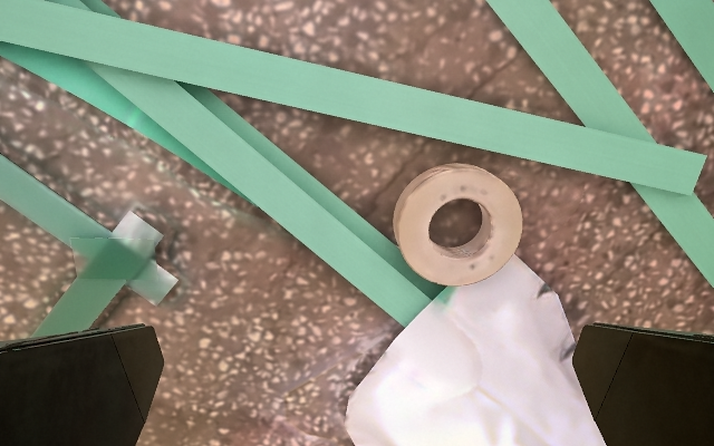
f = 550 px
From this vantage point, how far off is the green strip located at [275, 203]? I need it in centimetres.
~19.7 cm
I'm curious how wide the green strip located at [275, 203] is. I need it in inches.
~0.6 in
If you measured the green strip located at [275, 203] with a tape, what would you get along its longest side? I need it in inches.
~5.4 in
